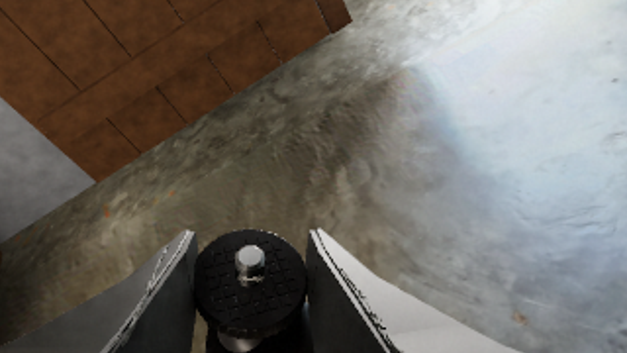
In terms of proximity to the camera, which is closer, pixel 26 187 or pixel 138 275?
pixel 138 275

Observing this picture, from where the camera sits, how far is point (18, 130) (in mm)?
1283

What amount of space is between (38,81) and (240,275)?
126.5 centimetres

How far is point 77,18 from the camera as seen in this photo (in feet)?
3.706

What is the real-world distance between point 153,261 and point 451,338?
0.172ft

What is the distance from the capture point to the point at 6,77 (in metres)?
1.150

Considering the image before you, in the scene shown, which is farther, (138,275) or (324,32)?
(324,32)

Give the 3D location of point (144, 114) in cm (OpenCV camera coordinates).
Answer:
(-44.2, -16.0, 134.7)

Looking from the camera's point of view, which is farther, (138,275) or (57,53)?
(57,53)

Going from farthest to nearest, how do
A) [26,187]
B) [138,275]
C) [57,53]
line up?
[26,187] → [57,53] → [138,275]

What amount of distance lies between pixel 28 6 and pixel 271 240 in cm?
118.6

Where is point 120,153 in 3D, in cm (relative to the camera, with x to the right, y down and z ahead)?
(-52.1, -6.1, 139.5)

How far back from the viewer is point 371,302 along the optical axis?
7.5 centimetres

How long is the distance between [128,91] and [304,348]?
4.096 feet

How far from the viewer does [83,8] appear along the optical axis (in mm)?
1121

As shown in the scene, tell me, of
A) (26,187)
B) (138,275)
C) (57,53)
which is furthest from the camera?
(26,187)

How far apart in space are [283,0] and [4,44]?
2.107 ft

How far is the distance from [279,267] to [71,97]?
1.279 metres

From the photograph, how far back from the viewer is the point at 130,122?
1.346 metres

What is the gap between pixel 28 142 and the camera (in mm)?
1313

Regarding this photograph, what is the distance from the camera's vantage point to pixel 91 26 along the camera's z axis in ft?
3.780

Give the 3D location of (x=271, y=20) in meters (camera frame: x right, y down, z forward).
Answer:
(-0.107, -0.390, 1.316)

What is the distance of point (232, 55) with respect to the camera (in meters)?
1.337
